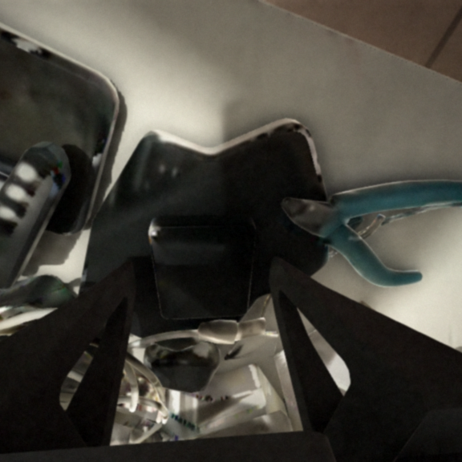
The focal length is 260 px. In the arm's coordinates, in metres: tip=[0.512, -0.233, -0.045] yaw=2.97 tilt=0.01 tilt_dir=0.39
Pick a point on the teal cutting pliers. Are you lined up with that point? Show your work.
Teal cutting pliers: at (411, 192)
Where the gripper would land: (203, 262)
Gap right in the image ≈ 0.089 m
Gap up in the image ≈ 0.034 m
Image right, in the arm's axes = (cos(yaw), sin(yaw)) = (cos(2.97), sin(2.97)) = (-0.985, 0.171)
Image up, in the arm's axes = (-sin(yaw), cos(yaw)) = (-0.171, -0.985)
Move = gap right × image right + gap up × image up = 0.089 × (-0.985, 0.171) + 0.034 × (-0.171, -0.985) = (-0.093, -0.018) m
New position = tip + move = (0.512, -0.233) + (-0.093, -0.018) = (0.419, -0.251) m
Length of the move = √((-0.093)² + (-0.018)²) = 0.095 m
Lined up (within 0.02 m)? 0.095 ≥ 0.02, so no
